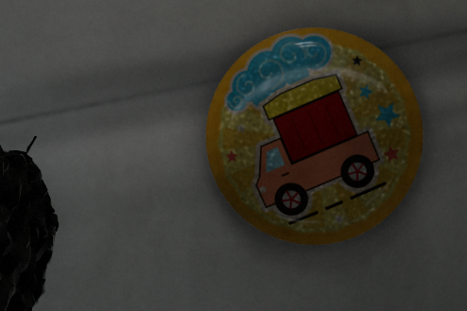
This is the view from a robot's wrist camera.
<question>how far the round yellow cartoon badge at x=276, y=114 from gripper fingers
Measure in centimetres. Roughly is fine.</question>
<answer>3 cm</answer>
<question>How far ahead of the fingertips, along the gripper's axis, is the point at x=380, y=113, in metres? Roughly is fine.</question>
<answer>0.03 m</answer>
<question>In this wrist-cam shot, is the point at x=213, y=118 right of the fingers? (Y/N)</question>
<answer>N</answer>
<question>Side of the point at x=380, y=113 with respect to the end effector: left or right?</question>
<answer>right</answer>
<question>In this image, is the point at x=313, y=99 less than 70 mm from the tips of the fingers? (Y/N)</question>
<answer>Y</answer>
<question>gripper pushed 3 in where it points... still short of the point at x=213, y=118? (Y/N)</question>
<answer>N</answer>
